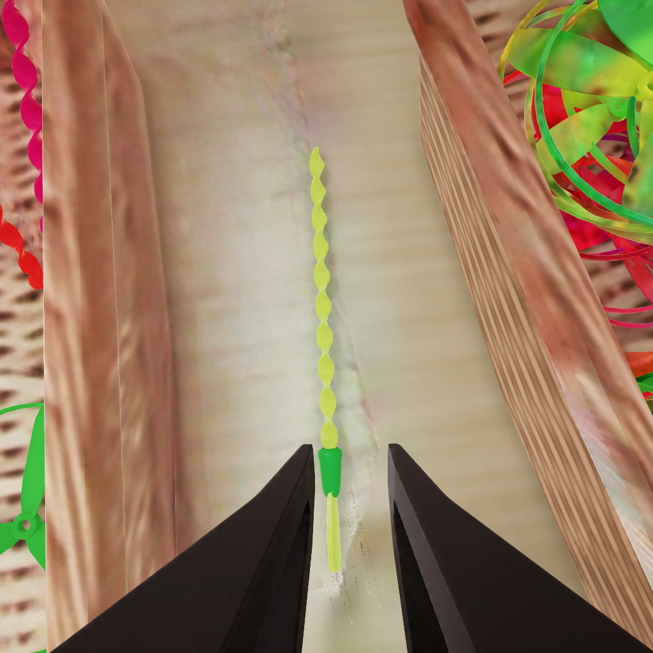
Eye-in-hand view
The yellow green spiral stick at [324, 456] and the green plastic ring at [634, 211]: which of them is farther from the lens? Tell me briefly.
Looks like the yellow green spiral stick.

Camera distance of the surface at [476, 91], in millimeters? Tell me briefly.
That's 157 millimetres.

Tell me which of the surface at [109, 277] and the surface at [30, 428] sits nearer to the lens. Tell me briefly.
Closer: the surface at [109, 277]

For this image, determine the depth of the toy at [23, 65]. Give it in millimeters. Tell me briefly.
Looks like 187 millimetres.

